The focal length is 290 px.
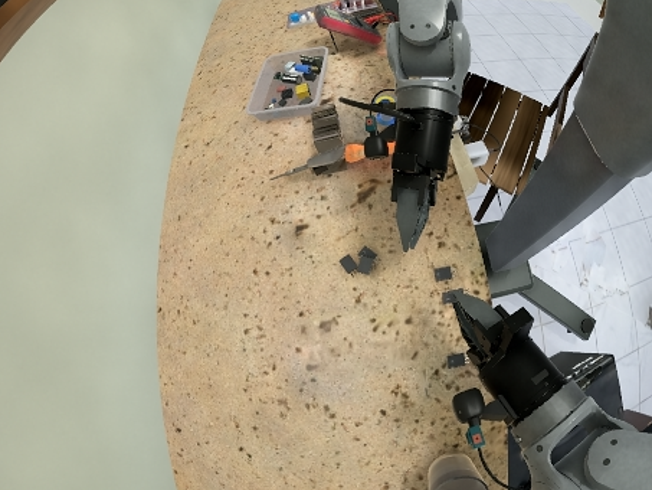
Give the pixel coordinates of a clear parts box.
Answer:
[269,88]

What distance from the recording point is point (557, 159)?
1.230 feet

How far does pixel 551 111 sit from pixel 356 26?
74.6cm

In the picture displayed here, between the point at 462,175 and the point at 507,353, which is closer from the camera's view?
the point at 507,353

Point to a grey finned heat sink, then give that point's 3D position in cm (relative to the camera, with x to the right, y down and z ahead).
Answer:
[327, 121], at (0.2, -22.1, 49.7)

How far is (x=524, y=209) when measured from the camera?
21.76 inches

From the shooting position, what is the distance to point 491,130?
0.79m

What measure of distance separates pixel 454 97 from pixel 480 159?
0.795 ft

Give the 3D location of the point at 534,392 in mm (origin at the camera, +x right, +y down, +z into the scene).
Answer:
(176, 127, 183)

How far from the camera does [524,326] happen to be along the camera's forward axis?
196 mm

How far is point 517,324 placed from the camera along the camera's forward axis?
0.20m

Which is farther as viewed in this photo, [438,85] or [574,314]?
[574,314]

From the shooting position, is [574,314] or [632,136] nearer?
[632,136]

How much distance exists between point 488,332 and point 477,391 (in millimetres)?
57

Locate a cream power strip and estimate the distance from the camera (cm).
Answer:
(464, 169), 45.9 cm

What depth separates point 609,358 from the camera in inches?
21.03

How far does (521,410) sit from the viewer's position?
0.18 metres

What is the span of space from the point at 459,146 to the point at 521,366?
0.40 meters

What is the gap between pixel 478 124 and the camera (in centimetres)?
80.2

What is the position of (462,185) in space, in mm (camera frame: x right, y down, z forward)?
(231, -100, 453)
